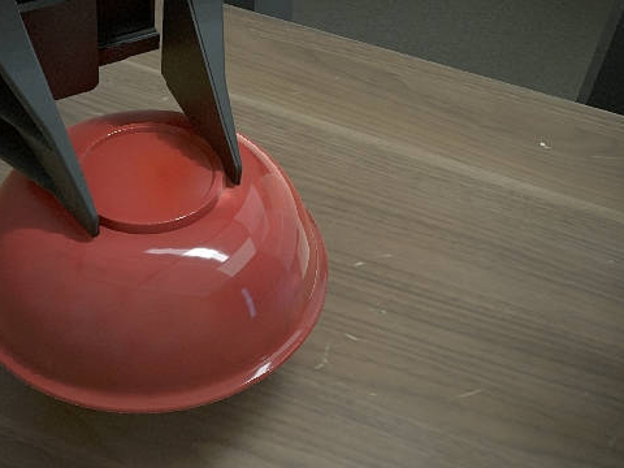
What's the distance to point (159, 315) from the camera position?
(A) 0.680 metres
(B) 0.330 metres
B
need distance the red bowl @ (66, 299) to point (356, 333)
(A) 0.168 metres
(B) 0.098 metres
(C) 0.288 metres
A
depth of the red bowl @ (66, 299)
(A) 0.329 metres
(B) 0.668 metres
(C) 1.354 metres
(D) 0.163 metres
A
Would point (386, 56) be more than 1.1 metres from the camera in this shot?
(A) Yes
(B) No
B
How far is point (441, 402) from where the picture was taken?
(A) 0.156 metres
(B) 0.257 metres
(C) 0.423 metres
C
